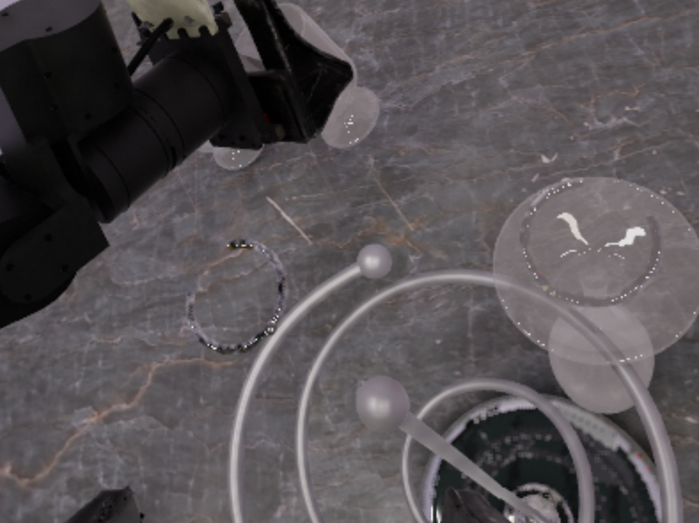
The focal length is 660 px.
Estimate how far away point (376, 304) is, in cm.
28.3
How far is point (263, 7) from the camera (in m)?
0.380
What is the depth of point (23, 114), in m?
0.313
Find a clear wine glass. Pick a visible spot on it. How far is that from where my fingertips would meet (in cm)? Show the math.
Where the fingertips would meet: at (287, 479), depth ≈ 11.0 cm
Clear wine glass: at (596, 241), depth ≈ 23.6 cm
Ahead = object depth − fingertip depth = 23.6 − 11.0 = 12.6 cm
Right of the fingertips ≈ 10.8 cm
Down from the fingertips ≈ -2.7 cm
Distance = √(ahead² + right² + down²) = √(12.6² + 10.8² + (-2.7)²) = 16.8 cm
